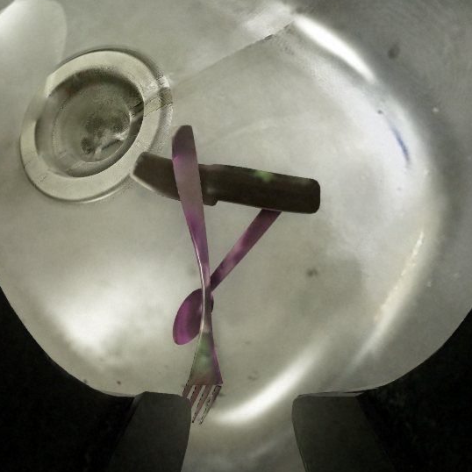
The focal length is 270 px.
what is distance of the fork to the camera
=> 14.0 centimeters
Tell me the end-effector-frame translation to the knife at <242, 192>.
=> right: 0.3 centimeters, up: 7.6 centimeters and forward: 7.1 centimeters
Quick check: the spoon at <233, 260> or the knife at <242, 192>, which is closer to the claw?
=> the spoon
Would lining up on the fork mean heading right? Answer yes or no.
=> no
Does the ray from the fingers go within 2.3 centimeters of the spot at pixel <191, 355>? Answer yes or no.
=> no
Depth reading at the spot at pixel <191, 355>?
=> 14.8 centimeters
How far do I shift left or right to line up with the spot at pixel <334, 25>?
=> right: 7.3 centimeters
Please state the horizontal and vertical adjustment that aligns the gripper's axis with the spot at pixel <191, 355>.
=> left: 2.9 centimeters and down: 2.5 centimeters
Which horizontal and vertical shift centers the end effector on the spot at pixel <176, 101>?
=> left: 4.1 centimeters and up: 13.9 centimeters
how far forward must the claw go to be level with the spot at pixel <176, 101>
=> 9.0 centimeters
